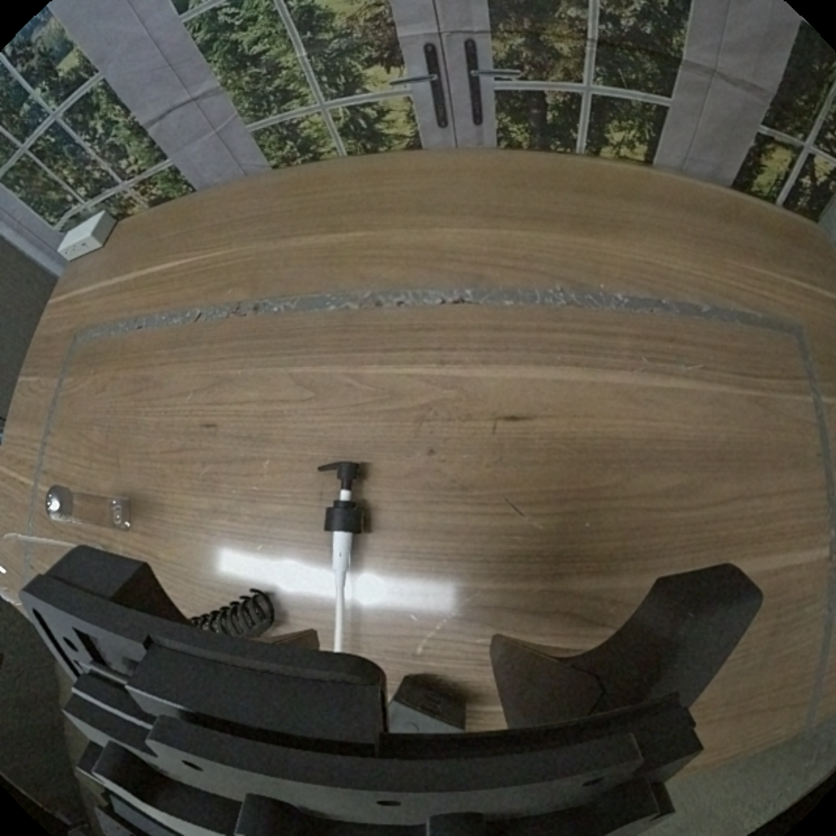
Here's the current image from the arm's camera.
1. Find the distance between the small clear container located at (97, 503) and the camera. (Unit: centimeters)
28.2 cm.
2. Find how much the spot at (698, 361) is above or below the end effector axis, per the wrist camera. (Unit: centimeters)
9.5 cm up.
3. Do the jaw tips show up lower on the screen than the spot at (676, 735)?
No.
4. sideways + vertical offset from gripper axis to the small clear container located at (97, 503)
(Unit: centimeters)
31.4 cm left, 3.4 cm down.
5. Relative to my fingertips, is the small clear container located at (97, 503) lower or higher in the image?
Higher.
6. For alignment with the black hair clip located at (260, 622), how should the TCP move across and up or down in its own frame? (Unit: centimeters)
11.9 cm left, 9.9 cm down.
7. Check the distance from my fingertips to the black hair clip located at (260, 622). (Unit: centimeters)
17.9 cm.
